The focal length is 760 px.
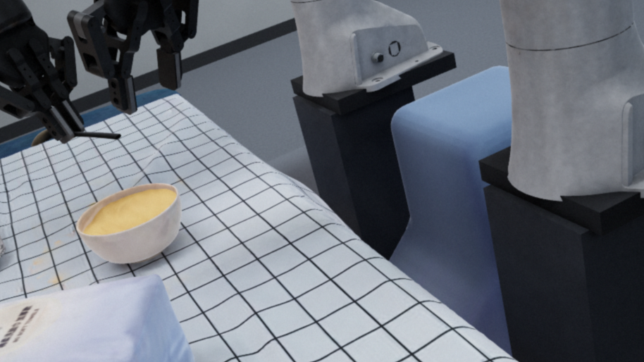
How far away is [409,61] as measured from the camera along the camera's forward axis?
1.156 m

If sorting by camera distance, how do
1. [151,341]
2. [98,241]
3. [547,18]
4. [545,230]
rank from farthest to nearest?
[98,241], [545,230], [547,18], [151,341]

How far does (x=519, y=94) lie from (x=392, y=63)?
0.454 m

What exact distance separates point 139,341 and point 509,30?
1.367 feet

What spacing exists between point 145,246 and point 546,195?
0.406m

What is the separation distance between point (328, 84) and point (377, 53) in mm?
84

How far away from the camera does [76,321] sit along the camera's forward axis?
53.8 centimetres

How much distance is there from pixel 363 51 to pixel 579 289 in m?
0.517

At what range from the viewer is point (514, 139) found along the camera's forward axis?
2.429 ft

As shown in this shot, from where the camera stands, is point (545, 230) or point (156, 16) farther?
point (545, 230)

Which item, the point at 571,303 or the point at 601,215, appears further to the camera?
the point at 571,303

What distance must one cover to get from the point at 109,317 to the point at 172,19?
0.276m

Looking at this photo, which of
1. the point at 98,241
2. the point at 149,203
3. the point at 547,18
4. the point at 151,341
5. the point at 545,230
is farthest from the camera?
the point at 149,203

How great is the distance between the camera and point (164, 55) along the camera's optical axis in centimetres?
70.3

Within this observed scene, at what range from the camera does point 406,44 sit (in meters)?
1.148

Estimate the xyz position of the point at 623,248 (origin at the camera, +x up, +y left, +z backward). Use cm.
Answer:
(-6.2, -27.7, -71.0)

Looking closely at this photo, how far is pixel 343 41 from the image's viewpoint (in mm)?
1092

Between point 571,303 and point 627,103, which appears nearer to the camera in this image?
point 627,103

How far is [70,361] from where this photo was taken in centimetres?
50.3

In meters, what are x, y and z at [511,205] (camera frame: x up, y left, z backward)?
(-0.024, -0.188, -0.765)

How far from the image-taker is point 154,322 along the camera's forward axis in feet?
1.800

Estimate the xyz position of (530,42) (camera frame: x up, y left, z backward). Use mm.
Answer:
(120, -180, -665)

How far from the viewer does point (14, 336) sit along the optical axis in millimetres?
537
